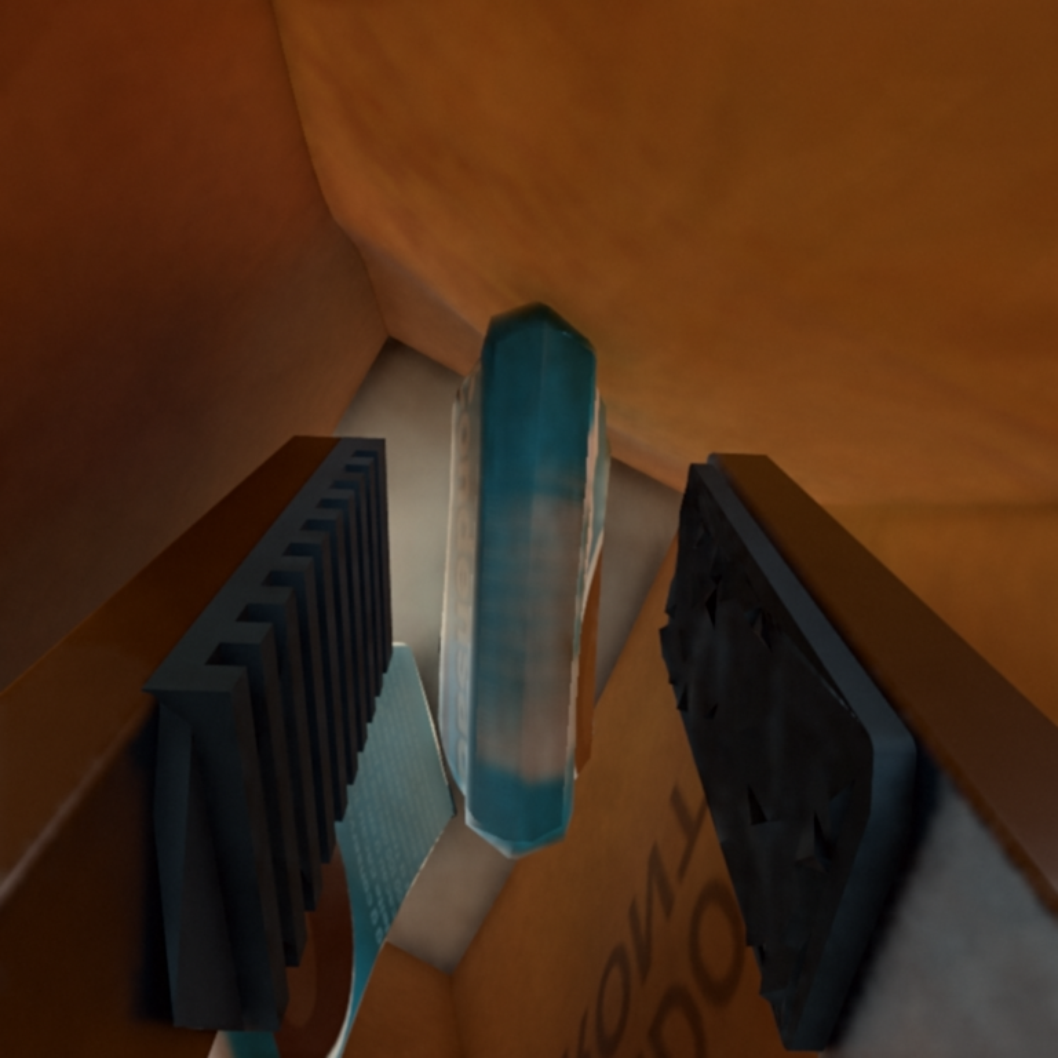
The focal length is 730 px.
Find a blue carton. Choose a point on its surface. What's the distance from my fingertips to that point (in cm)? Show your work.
Where the fingertips would meet: pixel (526, 557), depth ≈ 7.5 cm
Blue carton: pixel (548, 391), depth ≈ 9.9 cm
Forward = object depth − fingertip depth = 9.9 − 7.5 = 2.4 cm
Right of the fingertips ≈ 0.3 cm
Down from the fingertips ≈ -2.1 cm
Straight-line distance = √(forward² + right² + down²) = √(2.4² + 0.3² + (-2.1)²) = 3.2 cm
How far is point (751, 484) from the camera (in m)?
0.063
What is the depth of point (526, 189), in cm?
8.1
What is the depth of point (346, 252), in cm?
17.1
